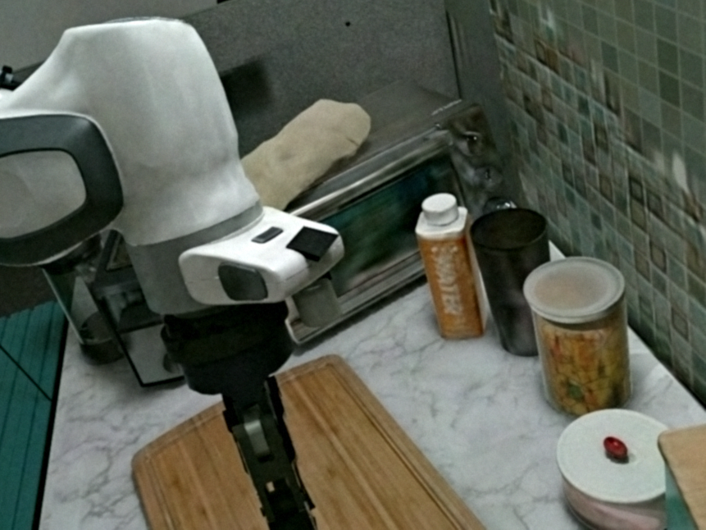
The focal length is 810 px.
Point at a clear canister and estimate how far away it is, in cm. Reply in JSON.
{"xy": [591, 362], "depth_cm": 83.7}
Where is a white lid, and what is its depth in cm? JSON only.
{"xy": [610, 453], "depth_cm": 75.3}
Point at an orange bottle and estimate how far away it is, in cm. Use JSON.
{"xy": [456, 299], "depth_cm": 102.2}
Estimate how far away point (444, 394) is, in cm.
98.0
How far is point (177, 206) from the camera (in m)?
0.465
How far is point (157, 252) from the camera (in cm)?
47.2
